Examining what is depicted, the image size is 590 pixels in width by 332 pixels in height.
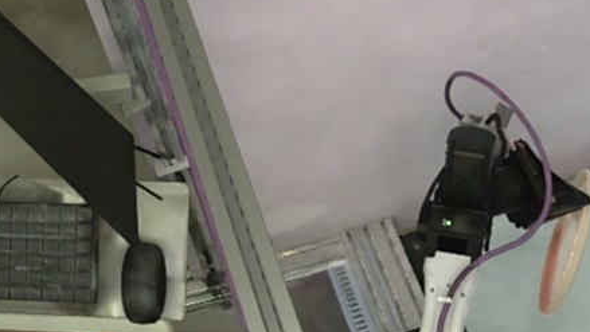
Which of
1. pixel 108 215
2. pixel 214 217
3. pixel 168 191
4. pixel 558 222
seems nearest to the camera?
pixel 214 217

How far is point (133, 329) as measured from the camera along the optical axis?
130.5 cm

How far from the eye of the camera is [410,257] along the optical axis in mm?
1701

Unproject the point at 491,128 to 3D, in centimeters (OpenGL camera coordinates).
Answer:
(25.0, 4.8, -133.3)

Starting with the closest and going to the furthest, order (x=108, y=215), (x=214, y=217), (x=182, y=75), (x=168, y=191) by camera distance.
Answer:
(x=214, y=217) < (x=182, y=75) < (x=108, y=215) < (x=168, y=191)

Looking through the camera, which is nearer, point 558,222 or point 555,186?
point 555,186

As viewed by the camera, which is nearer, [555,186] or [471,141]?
[471,141]

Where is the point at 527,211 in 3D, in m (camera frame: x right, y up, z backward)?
(0.295, -0.058, -1.326)

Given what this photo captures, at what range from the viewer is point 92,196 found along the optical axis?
1.18 metres

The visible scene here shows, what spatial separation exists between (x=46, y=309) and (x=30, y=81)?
0.35m

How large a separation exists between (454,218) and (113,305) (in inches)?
17.55

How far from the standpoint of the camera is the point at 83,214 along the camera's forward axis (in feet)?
4.25

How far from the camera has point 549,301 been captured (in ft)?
4.78

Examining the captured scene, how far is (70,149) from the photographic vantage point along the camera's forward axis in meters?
1.15

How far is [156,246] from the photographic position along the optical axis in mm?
1285

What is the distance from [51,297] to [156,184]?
19.6 centimetres

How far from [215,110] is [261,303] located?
0.452 feet

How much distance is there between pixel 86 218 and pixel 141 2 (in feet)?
1.94

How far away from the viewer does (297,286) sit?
5.479ft

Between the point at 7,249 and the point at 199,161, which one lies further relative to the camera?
the point at 7,249

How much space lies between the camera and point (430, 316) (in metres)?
1.18

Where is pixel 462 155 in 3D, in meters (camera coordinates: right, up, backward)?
(0.197, 0.012, -1.225)

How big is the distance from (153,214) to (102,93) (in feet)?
0.65
